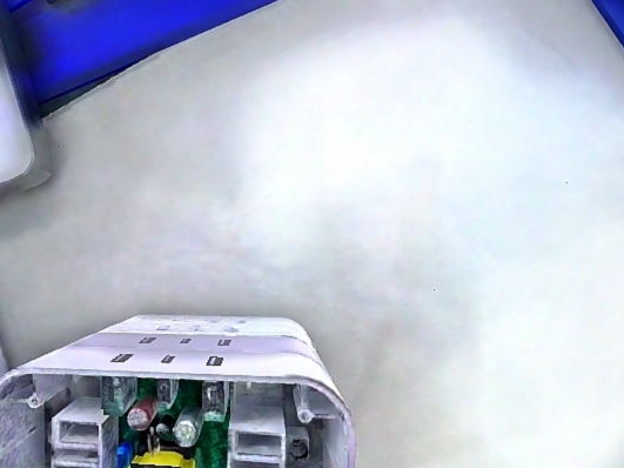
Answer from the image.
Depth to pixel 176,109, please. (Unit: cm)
From the lens, pixel 176,109 is about 18.8 centimeters away.

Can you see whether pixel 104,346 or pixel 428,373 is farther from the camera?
Of pixel 104,346 and pixel 428,373, the more distant from the viewpoint is pixel 428,373.

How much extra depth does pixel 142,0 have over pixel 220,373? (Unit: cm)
Behind pixel 220,373, at a greater camera distance, sits pixel 142,0, by 9.6 centimeters.

